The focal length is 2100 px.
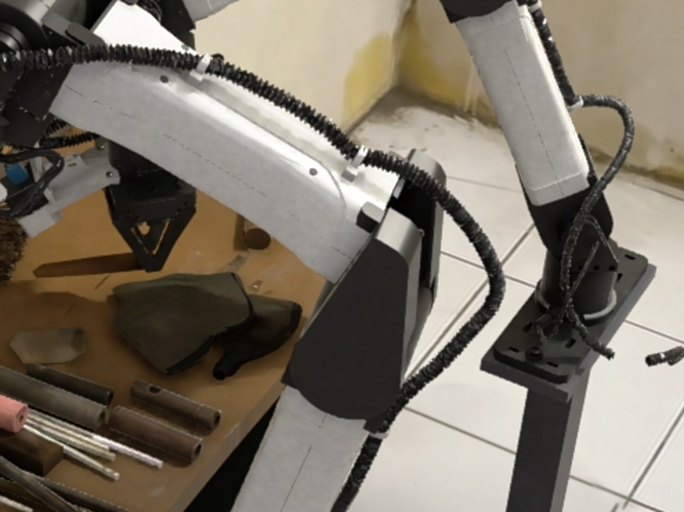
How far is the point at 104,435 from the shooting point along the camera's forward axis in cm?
164.1

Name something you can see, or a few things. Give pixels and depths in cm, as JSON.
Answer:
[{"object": "dark cloth", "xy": [173, 302], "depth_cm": 174.3}, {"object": "brown strip", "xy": [49, 269], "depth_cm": 172.3}]

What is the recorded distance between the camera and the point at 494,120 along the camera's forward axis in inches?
113.49

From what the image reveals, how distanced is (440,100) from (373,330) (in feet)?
5.943

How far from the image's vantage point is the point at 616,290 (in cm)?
183.4

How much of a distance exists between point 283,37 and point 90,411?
0.993m

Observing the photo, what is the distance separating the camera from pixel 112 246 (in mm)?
1838

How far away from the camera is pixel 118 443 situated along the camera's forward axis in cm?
162.8

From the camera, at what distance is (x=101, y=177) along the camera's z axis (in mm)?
1656

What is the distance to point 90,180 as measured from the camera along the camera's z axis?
65.29 inches

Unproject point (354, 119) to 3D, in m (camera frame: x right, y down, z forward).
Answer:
(0.017, -0.186, 2.852)

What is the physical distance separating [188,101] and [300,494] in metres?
0.263

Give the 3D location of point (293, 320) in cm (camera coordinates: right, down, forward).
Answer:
(-4.1, 5.4, 176.4)

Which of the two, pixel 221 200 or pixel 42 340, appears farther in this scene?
pixel 42 340

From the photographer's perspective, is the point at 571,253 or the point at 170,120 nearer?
the point at 170,120

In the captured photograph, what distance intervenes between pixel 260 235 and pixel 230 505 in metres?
0.286

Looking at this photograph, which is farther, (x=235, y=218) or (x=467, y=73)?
(x=467, y=73)

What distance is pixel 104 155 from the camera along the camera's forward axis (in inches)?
66.08
